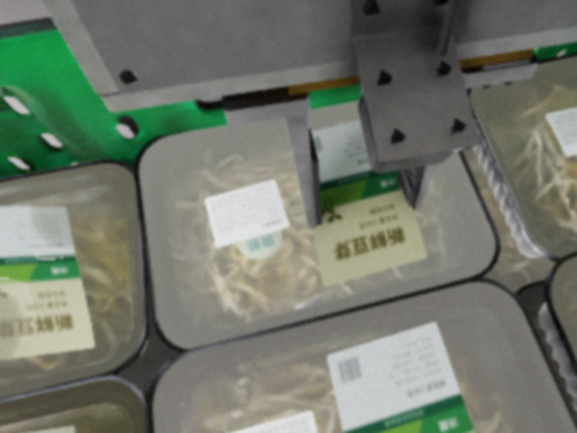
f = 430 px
How far is the surface at <13, 276> from me, looking through this camera? Roughly is fine. Answer in a sentence.
=> It's 24cm away.
Which one's nearer, the surface at <232, 116> or the surface at <462, 10>? Tell me briefly.
=> Looks like the surface at <462, 10>.
Are the camera and the surface at <64, 311> less than 35cm apart? (yes/no)
=> yes
ok so the surface at <390, 354> and the surface at <3, 162>, which one is further away from the camera in this shot
Answer in a sentence.
=> The surface at <3, 162> is more distant.
How far off is the surface at <46, 349> from whoever took this picture? Roughly is fine. Tell me briefly.
=> Estimated at 22cm.
